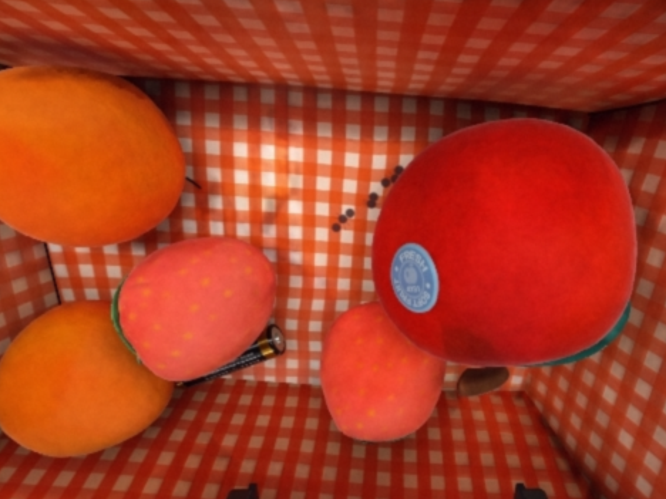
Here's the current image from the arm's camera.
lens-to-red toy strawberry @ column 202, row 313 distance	0.14 m
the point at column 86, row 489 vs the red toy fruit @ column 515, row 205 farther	the point at column 86, row 489
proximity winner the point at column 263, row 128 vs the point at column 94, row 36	the point at column 94, row 36
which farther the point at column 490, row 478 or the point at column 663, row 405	the point at column 490, row 478
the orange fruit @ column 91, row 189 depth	0.13 m
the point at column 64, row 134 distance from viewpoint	0.12 m
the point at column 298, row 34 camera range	0.11 m
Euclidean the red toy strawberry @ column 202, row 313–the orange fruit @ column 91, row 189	0.05 m
